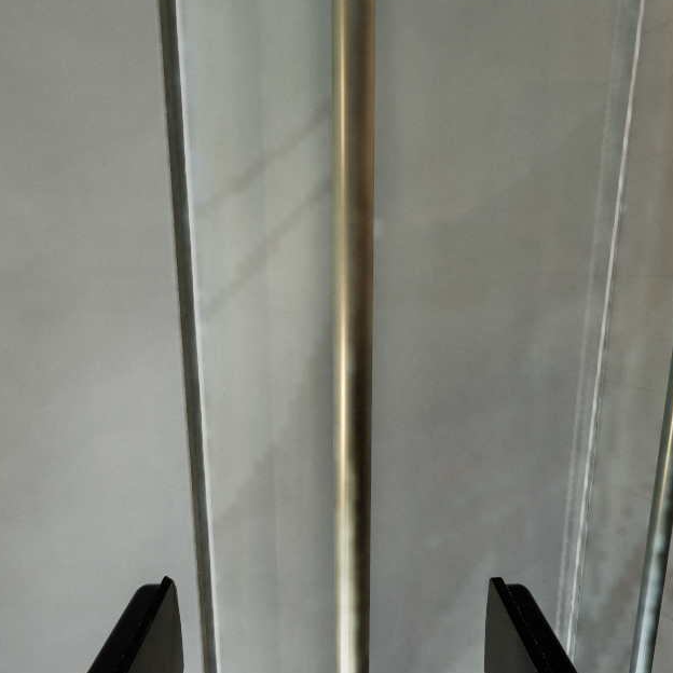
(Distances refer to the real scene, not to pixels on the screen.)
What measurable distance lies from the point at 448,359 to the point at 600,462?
16.5cm

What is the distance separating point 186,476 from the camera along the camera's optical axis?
13.9 centimetres

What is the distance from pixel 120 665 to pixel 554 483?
250 millimetres

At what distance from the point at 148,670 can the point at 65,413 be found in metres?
0.07

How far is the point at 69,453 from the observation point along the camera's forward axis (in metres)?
0.12

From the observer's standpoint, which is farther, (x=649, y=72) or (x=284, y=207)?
(x=649, y=72)

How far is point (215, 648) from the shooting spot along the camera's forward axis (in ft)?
0.51

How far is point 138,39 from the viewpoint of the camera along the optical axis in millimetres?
114

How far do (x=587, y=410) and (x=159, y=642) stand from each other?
25.8 cm

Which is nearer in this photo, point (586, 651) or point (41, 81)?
point (41, 81)

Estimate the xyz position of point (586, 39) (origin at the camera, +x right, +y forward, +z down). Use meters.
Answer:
(0.120, 0.207, -0.143)

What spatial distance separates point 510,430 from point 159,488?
0.17 metres

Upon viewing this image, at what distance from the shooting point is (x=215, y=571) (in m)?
0.15

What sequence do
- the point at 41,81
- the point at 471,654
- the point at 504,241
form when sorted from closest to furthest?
the point at 41,81
the point at 504,241
the point at 471,654

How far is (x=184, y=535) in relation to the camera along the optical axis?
14.2cm

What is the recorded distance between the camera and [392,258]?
0.17 metres

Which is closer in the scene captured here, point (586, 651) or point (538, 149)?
point (538, 149)

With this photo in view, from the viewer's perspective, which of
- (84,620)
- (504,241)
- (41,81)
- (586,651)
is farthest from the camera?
(586,651)

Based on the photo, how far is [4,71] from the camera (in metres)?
0.10

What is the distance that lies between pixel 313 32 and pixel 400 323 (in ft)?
0.34

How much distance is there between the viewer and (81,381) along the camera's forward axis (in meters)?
0.12

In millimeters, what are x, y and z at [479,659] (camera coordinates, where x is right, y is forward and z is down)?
(79, 239, 179)

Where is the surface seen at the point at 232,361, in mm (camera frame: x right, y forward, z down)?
(-34, 140, 8)
